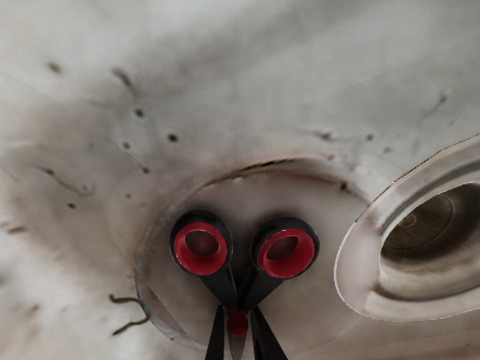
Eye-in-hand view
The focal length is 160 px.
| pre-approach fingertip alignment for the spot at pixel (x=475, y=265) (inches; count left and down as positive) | -5.9, -1.0 |
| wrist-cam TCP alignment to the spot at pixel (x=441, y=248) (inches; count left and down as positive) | -5.6, -1.1 |
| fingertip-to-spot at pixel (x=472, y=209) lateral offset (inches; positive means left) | -5.7 |
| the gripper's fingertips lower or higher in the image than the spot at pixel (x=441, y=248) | lower |
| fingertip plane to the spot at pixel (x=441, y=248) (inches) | 1.0 |
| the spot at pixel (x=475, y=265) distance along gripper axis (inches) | 0.5 |
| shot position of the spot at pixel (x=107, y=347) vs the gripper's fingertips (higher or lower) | lower |
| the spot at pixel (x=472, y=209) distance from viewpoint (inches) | 4.0 |
